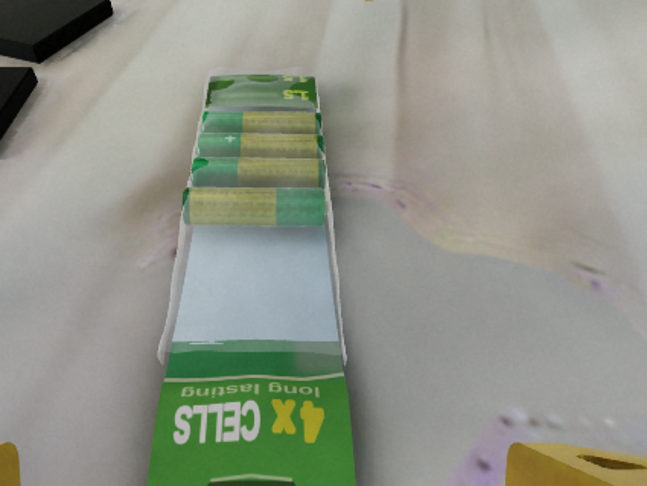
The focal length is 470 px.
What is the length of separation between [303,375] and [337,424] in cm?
1.5

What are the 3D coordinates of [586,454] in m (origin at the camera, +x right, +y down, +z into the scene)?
(0.032, 0.026, 0.065)

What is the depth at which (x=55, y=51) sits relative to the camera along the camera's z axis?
0.228m

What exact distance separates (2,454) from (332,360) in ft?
0.270

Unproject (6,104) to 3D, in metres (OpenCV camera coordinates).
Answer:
(-0.140, -0.061, 0.187)

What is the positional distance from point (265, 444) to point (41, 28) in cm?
24.1

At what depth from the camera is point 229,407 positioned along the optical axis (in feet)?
0.376

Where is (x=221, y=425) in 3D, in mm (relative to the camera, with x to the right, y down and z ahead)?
(-25, 43, 113)

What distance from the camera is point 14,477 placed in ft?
0.216

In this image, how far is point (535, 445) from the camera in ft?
0.226

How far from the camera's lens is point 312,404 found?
0.387 ft

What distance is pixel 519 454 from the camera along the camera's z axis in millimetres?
70

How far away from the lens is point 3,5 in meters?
0.240

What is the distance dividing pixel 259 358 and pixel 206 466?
0.029 m

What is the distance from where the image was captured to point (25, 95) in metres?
0.201

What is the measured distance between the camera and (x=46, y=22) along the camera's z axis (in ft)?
0.757
